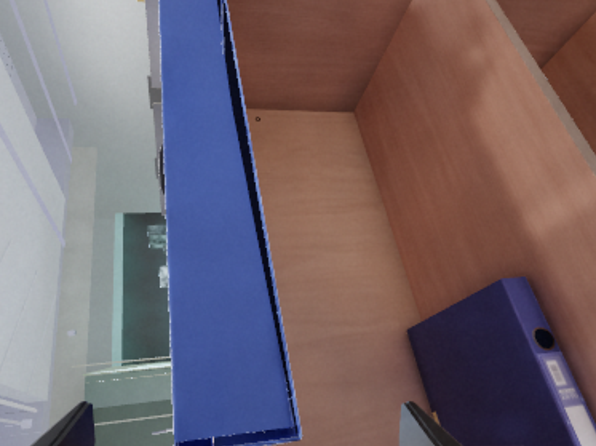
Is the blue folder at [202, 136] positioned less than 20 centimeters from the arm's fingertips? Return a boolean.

True

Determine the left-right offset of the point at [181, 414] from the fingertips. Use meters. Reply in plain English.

Centering the tool tip on the point at [181, 414] calls for a sideways translation of 0.019 meters to the left.

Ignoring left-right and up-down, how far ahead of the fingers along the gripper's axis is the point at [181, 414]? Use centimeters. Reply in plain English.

Along the tool axis, the point at [181, 414] sits beyond the tool tip by 1.8 centimeters.

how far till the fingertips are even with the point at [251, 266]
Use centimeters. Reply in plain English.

The gripper's remaining advance to be level with the point at [251, 266] is 5.1 centimeters.

